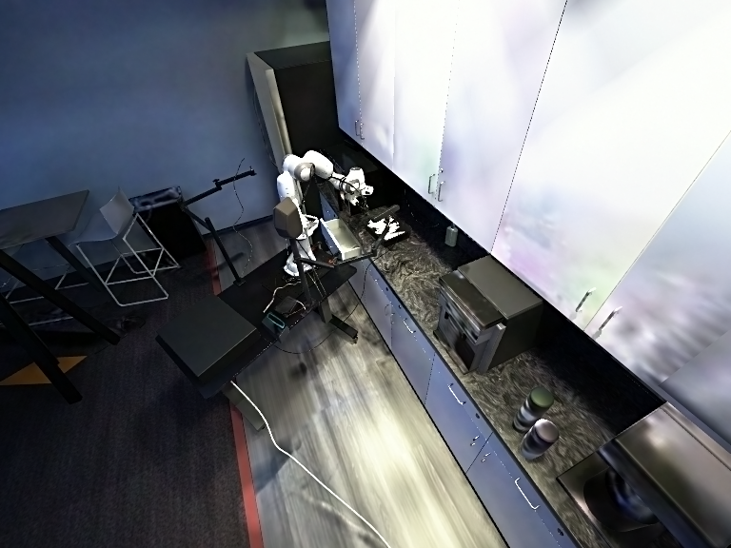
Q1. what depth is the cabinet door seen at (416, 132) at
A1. 161 cm.

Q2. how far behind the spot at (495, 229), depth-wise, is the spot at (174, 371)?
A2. 121 cm.

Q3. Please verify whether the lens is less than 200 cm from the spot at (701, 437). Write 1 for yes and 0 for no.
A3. 1

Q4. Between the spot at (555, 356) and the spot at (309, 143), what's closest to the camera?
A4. The spot at (555, 356).

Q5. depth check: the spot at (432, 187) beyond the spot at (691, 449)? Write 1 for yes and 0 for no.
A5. 1

